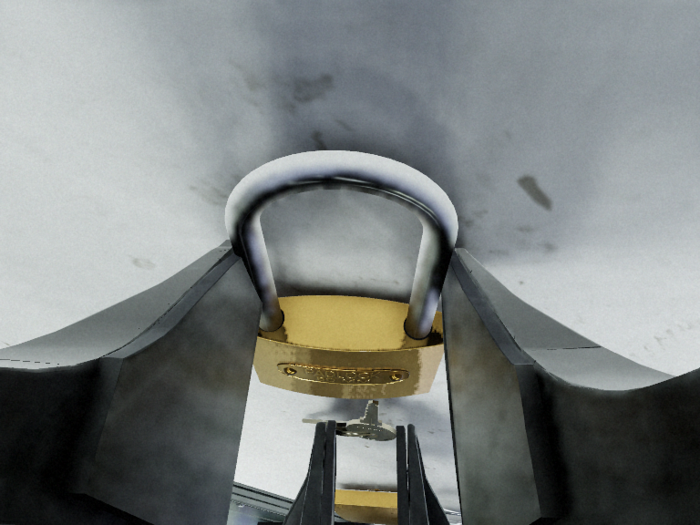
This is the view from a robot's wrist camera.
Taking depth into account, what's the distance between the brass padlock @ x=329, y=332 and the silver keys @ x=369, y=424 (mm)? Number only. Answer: 83
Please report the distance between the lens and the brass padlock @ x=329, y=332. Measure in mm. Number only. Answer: 171
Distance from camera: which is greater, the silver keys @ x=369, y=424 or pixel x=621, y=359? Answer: silver keys @ x=369, y=424
